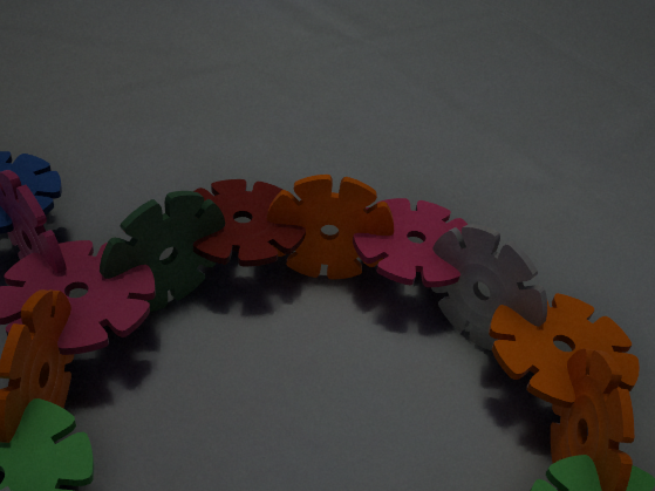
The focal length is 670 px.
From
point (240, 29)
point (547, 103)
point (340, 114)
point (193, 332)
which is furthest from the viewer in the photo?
point (240, 29)

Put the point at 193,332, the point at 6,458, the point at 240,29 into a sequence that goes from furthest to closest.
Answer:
1. the point at 240,29
2. the point at 193,332
3. the point at 6,458

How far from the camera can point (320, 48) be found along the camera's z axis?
0.291m

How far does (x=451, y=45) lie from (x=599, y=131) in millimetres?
84

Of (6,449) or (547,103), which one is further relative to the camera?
(547,103)

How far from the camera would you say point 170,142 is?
0.732 feet

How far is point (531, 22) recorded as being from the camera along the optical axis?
0.343 meters

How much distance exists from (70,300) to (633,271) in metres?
0.157

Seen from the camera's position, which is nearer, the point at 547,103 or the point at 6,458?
the point at 6,458

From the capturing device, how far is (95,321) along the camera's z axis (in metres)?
0.138

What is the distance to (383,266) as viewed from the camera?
0.528 feet

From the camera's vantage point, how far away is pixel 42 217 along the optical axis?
143mm

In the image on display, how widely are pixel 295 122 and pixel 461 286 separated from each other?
105mm

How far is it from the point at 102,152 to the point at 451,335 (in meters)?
0.125

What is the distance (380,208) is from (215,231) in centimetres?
4.1

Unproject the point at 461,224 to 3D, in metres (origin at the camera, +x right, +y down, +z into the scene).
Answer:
(0.036, -0.006, 0.177)

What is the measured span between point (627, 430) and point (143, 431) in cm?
9.4

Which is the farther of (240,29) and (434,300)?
(240,29)

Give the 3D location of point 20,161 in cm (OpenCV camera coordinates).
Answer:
(-8.1, -2.2, 17.7)

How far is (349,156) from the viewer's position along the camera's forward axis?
0.751ft

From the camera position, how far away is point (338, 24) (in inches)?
12.35

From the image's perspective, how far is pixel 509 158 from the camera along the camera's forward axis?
23.9cm

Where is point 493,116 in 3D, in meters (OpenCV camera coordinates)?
(0.065, -0.051, 0.262)
